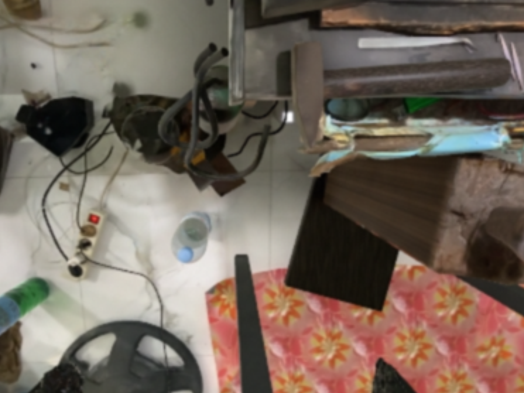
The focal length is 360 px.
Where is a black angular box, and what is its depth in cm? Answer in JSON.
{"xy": [54, 120], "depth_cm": 98.1}
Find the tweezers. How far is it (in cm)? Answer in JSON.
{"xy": [374, 43], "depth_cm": 37.5}
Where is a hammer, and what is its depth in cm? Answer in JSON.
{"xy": [482, 72], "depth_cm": 36.1}
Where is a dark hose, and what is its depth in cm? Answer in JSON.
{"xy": [221, 54], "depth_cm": 42.0}
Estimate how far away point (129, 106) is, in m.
0.96
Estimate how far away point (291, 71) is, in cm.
37.7
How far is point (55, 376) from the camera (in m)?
0.10
